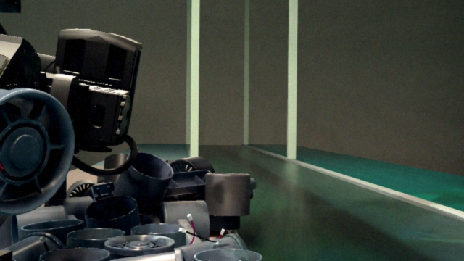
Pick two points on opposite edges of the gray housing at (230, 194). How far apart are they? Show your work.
Real size ≈ 6.0 cm
Endpoints: (205, 194), (250, 194)
Size in the image = 250 − 205 = 45 px
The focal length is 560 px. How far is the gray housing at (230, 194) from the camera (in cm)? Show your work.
Distance = focal length × real size ÷ size in the image = 560 × 6.0 ÷ 45 = 74.7 cm
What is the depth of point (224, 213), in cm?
72.6
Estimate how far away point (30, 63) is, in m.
0.345
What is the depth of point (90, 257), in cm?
46.0
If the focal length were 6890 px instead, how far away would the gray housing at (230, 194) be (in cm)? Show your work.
Distance = focal length × real size ÷ size in the image = 6890 × 6.0 ÷ 45 = 918.7 cm
